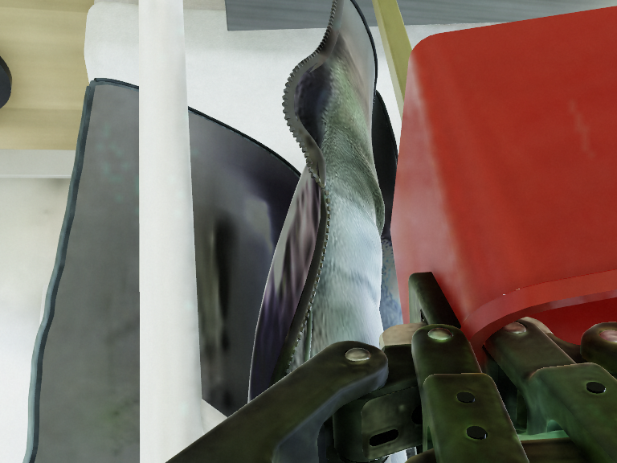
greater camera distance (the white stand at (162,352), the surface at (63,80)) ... the surface at (63,80)
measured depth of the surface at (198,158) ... 75.0 centimetres
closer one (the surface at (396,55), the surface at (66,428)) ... the surface at (66,428)
